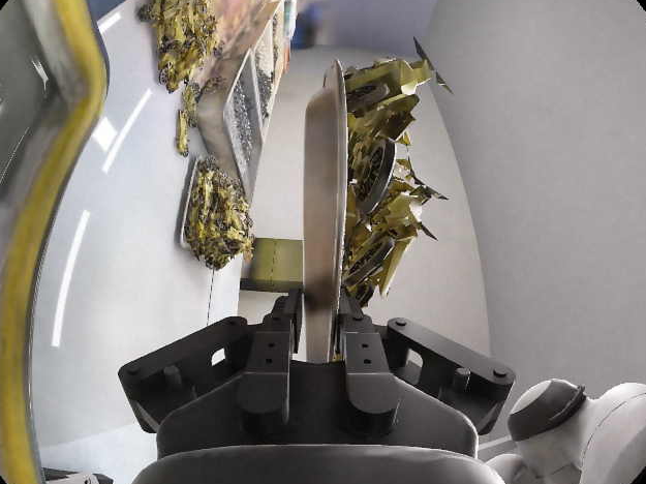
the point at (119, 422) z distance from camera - 11.8 in
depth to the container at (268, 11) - 40.1 in
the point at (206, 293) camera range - 32.0 in
